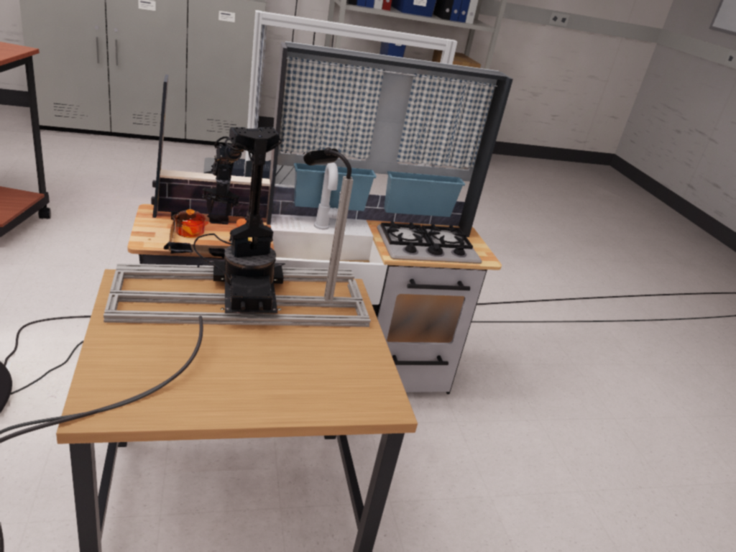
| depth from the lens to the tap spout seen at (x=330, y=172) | 1.76 m. |
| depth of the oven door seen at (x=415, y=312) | 1.92 m. |
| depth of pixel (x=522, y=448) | 1.97 m. |
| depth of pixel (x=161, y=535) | 1.49 m. |
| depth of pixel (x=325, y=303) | 1.55 m. |
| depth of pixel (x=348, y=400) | 1.26 m. |
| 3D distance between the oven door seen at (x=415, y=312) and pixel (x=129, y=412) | 1.00 m. |
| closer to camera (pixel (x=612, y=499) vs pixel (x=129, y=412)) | Pixel (x=129, y=412). |
